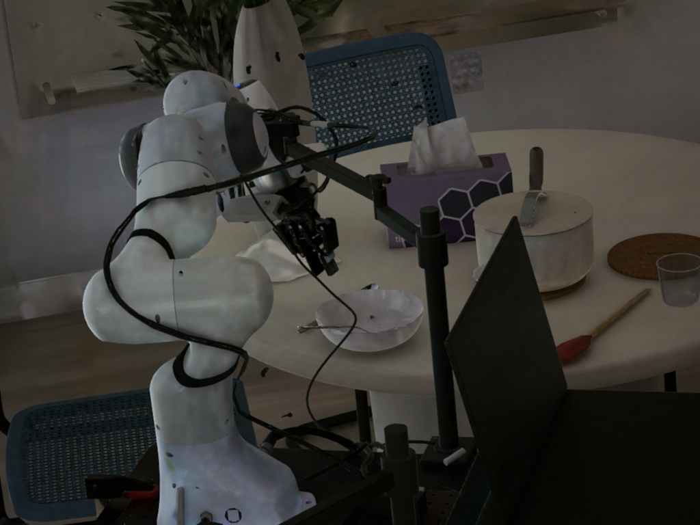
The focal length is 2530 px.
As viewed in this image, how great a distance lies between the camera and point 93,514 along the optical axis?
4.378 meters

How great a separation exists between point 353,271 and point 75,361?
180.0cm

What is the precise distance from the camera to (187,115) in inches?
143.47

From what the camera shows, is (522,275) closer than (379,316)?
Yes

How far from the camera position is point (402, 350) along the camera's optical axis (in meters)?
4.097

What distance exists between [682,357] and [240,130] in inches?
34.32

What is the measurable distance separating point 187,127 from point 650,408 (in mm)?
755

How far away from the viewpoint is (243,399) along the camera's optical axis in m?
4.736

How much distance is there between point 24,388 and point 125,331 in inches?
103.26

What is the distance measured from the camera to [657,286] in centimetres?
425.1

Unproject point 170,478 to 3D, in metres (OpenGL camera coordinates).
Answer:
(-0.247, -0.297, -3.478)

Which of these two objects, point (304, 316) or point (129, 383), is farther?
point (129, 383)

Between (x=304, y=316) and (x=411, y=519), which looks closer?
(x=411, y=519)

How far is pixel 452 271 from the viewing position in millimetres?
4383

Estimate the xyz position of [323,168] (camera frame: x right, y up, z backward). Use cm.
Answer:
(-4.1, 14.5, -389.9)

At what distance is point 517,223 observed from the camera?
3.520 m

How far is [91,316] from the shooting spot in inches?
133.60

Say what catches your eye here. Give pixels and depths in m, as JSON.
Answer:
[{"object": "chair", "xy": [17, 478], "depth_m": 4.488}, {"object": "spatula", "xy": [571, 352], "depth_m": 4.010}, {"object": "clear glass", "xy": [674, 292], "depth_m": 4.145}, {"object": "white cookware", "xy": [556, 208], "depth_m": 4.268}]
